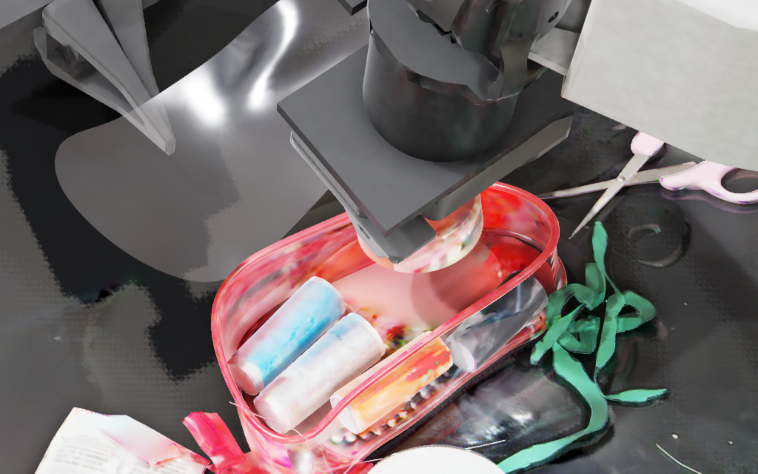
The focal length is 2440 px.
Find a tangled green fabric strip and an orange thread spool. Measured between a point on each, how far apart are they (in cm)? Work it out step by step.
Tangled green fabric strip: at (574, 371), depth ≈ 101.2 cm
Orange thread spool: at (431, 360), depth ≈ 99.5 cm
Gap in the image plane ≈ 6.0 cm
Depth gap = 101.2 − 99.5 = 1.7 cm
Straight-line distance = √(gap in the image plane² + depth gap²) = √(6.0² + 1.7²) = 6.2 cm
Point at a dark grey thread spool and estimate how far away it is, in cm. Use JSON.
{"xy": [485, 340], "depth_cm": 100.3}
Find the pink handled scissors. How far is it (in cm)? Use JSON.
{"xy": [704, 180], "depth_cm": 106.5}
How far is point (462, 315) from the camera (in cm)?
99.5
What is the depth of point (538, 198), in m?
1.032
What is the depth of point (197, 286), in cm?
107.1
